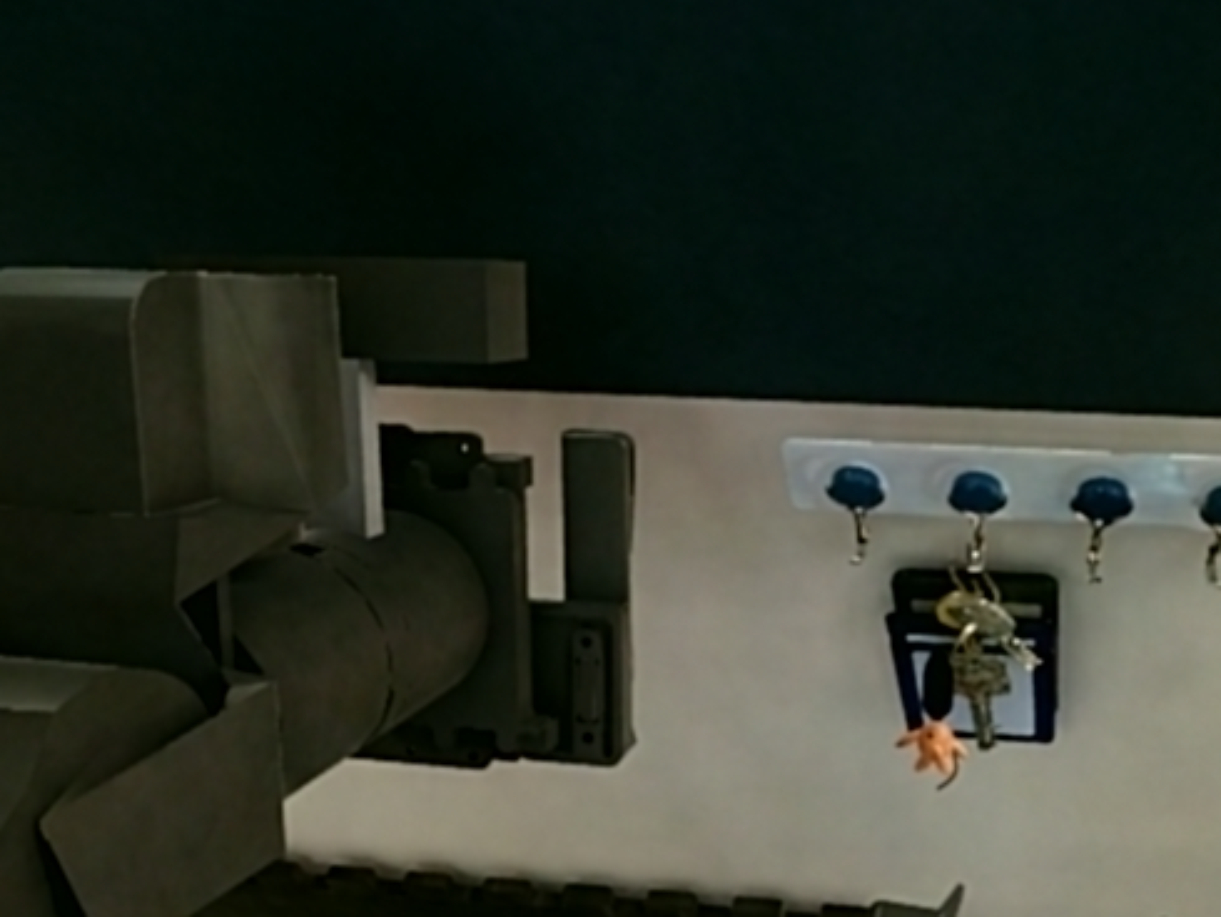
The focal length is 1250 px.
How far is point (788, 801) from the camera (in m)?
0.71
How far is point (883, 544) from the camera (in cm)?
49.2
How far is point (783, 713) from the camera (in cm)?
62.5
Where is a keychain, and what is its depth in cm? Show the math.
Location: (963, 646)
Edge pixels: (897, 678), (1056, 665)
Apparent size = sqrt((1056 - 897)^2 + (678 - 665)^2) = 160 px
Actual size: about 7.0 cm
Depth = focal length * actual size / apparent size = 1250 * 7.0 / 160 = 54.7 cm
